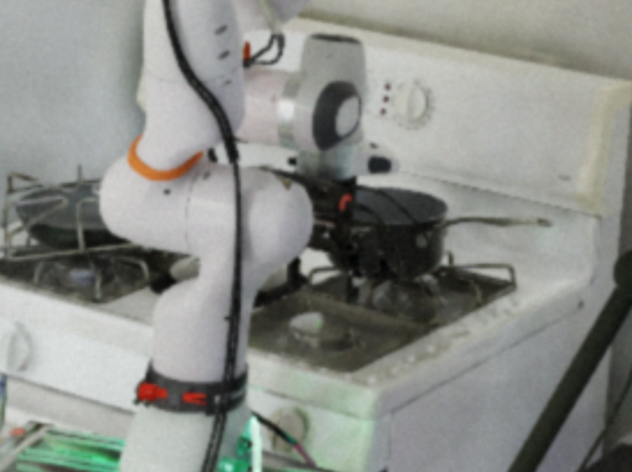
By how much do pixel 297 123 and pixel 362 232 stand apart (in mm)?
203

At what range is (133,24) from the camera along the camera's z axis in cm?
399.8

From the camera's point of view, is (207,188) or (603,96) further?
(603,96)

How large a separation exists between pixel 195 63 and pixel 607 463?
3.090ft

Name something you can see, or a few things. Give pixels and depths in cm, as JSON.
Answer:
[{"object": "burner cap", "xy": [322, 320], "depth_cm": 345.4}]

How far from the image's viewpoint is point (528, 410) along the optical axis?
3595 millimetres

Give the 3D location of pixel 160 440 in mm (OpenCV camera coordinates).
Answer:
(-178, 235, 3029)

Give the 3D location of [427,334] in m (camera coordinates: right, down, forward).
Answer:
(0.145, 0.128, 3.461)

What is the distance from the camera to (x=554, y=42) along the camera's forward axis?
3.879 m

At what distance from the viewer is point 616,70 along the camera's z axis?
3.833m

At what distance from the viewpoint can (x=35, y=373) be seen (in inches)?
138.09

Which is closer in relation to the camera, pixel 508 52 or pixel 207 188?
pixel 207 188

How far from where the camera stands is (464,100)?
12.172 ft

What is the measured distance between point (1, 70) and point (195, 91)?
92.2cm

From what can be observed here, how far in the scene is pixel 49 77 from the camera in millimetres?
3850

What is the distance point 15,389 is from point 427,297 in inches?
22.53

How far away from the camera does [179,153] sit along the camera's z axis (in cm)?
294.8
